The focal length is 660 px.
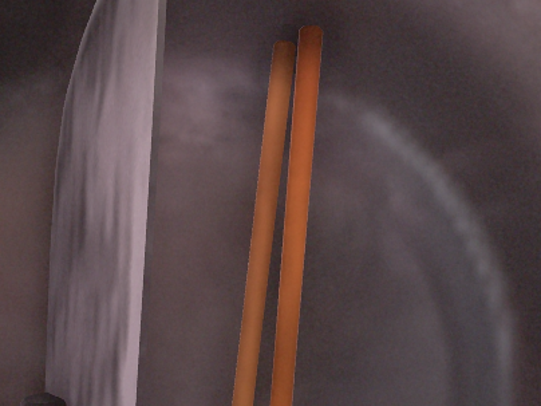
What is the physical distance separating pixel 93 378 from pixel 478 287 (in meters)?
0.135

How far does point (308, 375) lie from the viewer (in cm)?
24.2

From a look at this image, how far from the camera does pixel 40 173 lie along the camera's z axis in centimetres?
23.6

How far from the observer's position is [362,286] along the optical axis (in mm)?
240

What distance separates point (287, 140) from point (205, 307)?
0.067 m

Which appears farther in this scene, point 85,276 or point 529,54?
point 85,276

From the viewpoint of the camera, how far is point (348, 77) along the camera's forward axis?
22.3 cm

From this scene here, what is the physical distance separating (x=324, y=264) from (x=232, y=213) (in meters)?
0.038

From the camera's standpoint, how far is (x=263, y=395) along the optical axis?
24.3 centimetres

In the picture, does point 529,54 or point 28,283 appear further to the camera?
point 28,283

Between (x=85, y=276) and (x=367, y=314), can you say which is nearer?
(x=85, y=276)

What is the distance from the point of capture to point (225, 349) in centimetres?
24.1

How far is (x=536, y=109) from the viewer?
190 mm

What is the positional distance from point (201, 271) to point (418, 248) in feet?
0.258

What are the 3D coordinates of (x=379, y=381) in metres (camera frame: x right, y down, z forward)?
(0.040, 0.065, 0.242)

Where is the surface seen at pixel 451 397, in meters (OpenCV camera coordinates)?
(0.066, 0.071, 0.241)

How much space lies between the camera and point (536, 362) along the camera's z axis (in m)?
0.228
